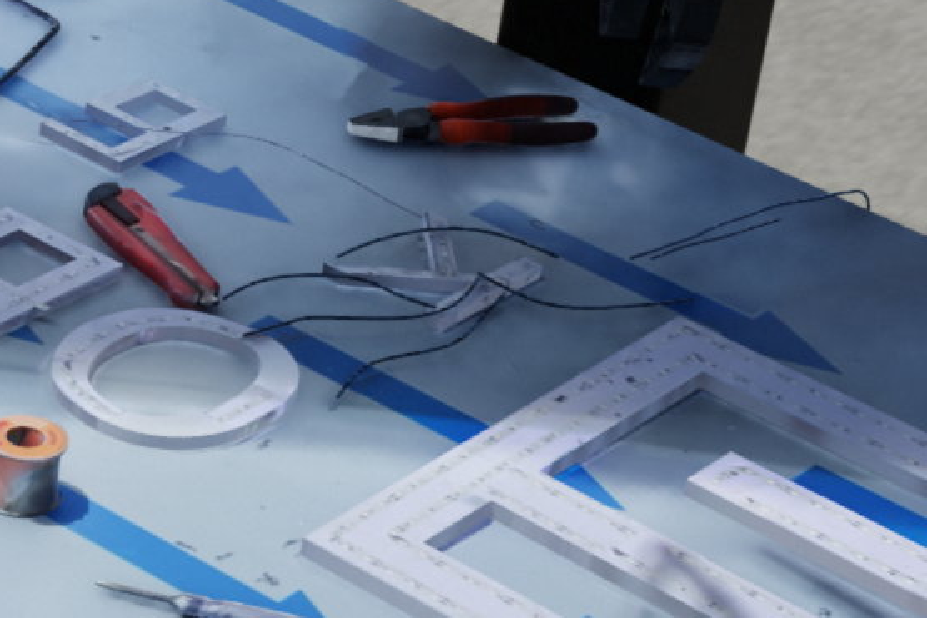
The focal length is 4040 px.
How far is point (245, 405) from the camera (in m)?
2.33
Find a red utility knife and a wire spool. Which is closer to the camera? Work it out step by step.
Red utility knife: pixel (149, 237), depth ≈ 248.1 cm
Wire spool: pixel (24, 463), depth ≈ 219.1 cm
Compare the depths: 219.1 < 248.1
Closer to the camera: wire spool
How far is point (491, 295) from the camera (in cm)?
248.6
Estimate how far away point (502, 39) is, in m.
3.11
